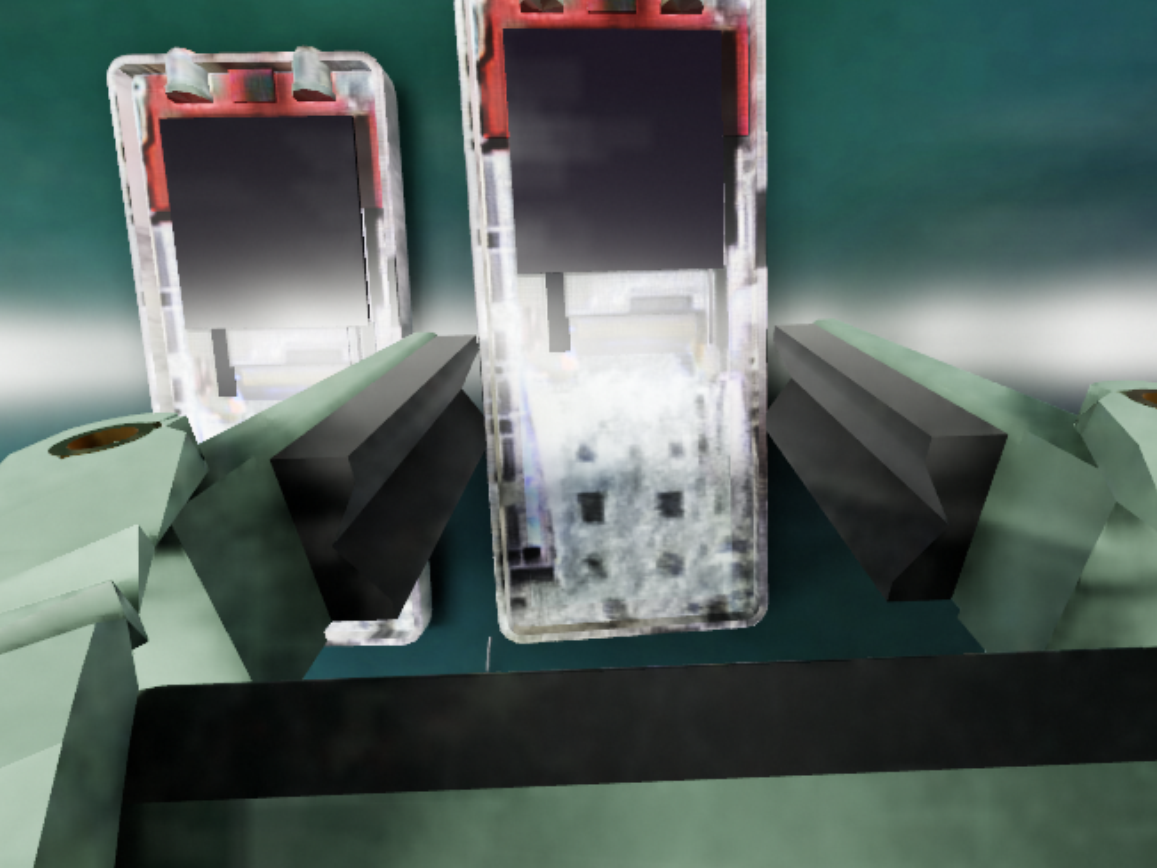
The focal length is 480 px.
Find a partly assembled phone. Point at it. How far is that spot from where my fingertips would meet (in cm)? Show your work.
Where the fingertips would meet: at (626, 372), depth ≈ 10.0 cm
Partly assembled phone: at (553, 86), depth ≈ 9.1 cm
Forward = object depth - fingertip depth = 9.1 - 10.0 = -0.9 cm
Right of the fingertips ≈ -1.4 cm
Down from the fingertips ≈ -5.4 cm
Total distance = √(forward² + right² + down²) = √((-0.9)² + (-1.4)² + (-5.4)²) = 5.7 cm
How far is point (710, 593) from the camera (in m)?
0.10
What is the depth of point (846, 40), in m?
0.11
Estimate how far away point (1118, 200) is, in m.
0.11
